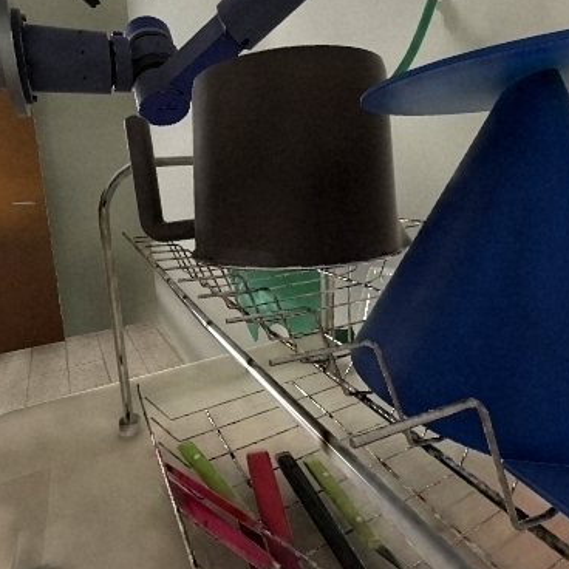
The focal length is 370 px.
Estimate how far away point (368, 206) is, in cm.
21.0
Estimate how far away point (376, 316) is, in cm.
14.8
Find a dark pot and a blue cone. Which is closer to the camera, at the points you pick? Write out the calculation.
Dark pot: pixel (337, 207), depth ≈ 20.2 cm
Blue cone: pixel (489, 271), depth ≈ 10.7 cm
Depths: 10.7 < 20.2
Closer: blue cone
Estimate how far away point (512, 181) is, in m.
0.107
